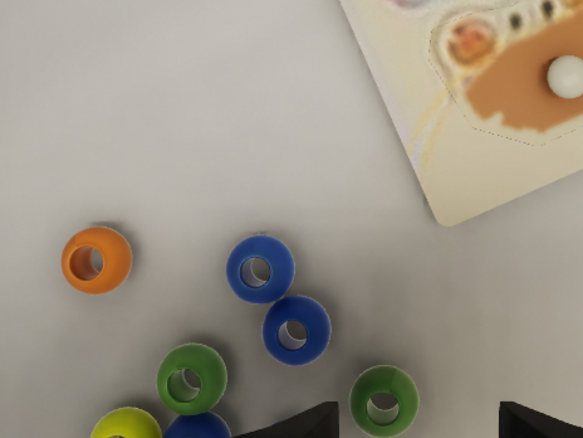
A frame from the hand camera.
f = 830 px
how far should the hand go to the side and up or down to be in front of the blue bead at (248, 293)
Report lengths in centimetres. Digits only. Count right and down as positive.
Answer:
-4.5, -0.4
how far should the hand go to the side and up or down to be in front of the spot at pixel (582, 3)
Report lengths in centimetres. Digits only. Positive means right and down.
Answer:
4.8, -8.0
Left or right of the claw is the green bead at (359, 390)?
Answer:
left
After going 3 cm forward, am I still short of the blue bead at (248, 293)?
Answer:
Yes
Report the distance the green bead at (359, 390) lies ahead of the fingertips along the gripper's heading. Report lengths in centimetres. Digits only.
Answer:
5.9
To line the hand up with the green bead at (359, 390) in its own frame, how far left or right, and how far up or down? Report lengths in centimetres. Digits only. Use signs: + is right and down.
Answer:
-1.4, 2.1
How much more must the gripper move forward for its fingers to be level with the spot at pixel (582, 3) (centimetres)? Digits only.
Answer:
9.0
